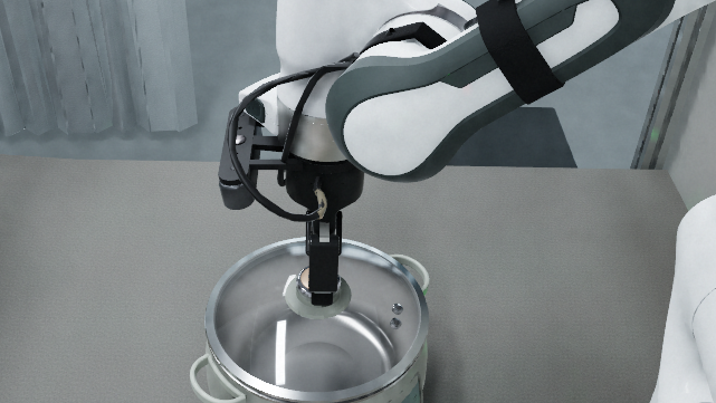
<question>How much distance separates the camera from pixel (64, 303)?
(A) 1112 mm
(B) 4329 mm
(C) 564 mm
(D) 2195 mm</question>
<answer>A</answer>
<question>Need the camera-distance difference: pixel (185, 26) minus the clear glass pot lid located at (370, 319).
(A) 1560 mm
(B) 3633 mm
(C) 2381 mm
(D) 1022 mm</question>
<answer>A</answer>
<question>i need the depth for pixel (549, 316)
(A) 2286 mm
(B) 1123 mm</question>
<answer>B</answer>
